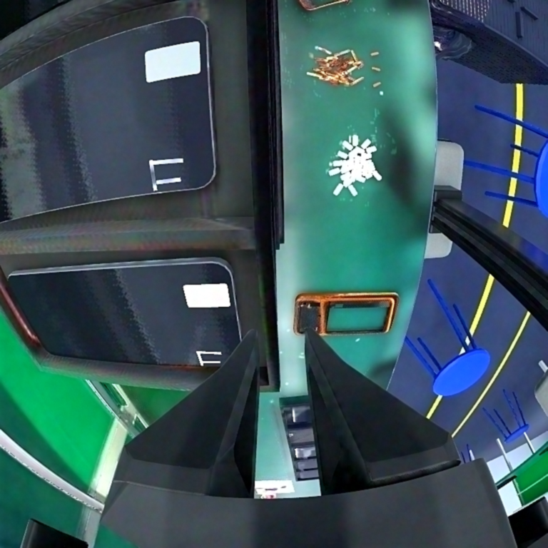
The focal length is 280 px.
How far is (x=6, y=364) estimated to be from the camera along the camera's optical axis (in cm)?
29.9

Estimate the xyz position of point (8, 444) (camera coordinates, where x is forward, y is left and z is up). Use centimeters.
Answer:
(21.4, 37.3, -24.0)

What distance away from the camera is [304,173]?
0.324 m

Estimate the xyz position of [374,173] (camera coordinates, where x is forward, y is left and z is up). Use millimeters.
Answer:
(320, -126, 125)

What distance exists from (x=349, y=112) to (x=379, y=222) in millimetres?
151

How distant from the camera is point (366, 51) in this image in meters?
0.244

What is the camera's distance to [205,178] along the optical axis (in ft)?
0.354

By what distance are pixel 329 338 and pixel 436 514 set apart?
445 mm

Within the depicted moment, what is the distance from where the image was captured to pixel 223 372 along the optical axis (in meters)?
0.074

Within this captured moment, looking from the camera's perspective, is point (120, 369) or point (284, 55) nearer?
point (120, 369)

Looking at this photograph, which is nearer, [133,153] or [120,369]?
[133,153]

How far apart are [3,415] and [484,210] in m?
1.800

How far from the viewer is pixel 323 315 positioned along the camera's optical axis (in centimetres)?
42.4

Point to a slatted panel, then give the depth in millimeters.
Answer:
[480, 40], 262 millimeters

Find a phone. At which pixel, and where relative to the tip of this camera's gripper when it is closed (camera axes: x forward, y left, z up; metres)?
(169, 297), offset (0.023, 0.057, 0.015)

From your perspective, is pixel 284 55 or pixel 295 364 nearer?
pixel 284 55

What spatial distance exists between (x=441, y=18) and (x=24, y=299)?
1.958 ft

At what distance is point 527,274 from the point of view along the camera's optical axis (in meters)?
0.427

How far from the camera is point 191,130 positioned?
97 millimetres
